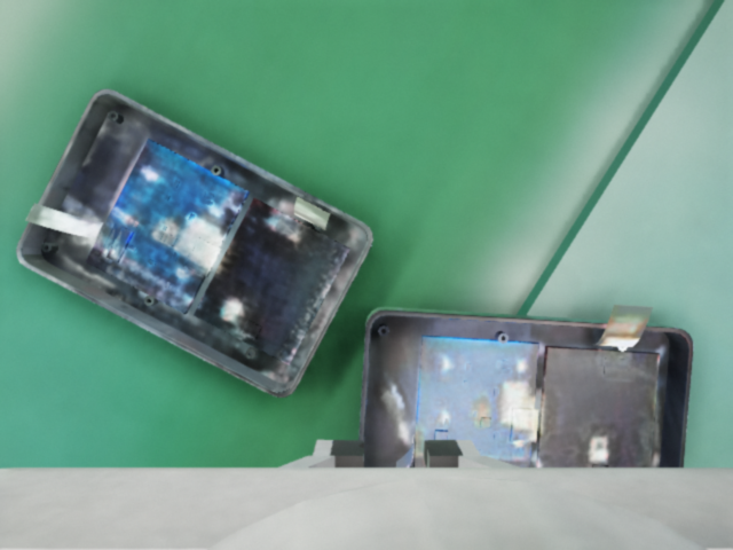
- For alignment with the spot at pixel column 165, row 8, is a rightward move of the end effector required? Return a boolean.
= False
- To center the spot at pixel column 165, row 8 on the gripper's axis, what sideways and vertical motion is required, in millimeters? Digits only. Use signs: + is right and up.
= (-91, 167)
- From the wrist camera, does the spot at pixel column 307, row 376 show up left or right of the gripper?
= left
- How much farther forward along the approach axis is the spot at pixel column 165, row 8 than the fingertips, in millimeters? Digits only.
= 60
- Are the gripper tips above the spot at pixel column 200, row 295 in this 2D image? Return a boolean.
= False
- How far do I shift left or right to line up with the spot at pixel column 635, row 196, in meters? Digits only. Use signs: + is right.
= 0.098
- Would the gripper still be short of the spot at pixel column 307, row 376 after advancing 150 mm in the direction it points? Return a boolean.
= False
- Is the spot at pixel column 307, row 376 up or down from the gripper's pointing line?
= up
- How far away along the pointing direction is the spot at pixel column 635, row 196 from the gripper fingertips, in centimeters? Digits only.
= 5.0
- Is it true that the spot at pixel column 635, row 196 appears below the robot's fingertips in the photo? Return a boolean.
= False
